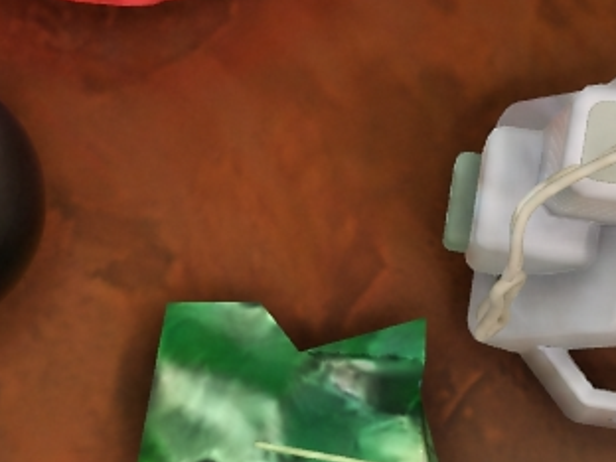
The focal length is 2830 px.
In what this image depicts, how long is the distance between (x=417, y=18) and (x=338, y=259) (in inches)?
2.71

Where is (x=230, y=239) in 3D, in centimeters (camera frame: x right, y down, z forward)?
(-2.0, 0.2, 74.1)

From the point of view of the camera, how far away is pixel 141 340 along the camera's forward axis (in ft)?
2.410

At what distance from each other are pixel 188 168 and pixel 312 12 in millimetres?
54

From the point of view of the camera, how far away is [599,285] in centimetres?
68.7

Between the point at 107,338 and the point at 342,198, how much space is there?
2.83 inches

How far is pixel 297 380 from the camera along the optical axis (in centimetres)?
71.1

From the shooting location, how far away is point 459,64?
2.471 ft

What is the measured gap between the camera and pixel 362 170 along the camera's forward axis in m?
0.746

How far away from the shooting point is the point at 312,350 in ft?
2.341

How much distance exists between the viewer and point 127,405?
2.398ft

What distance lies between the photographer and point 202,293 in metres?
0.738

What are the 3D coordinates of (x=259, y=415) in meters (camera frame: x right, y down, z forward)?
(-0.012, 0.046, 0.703)

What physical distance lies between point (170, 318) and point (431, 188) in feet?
0.264

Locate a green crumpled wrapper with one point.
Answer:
[340,415]
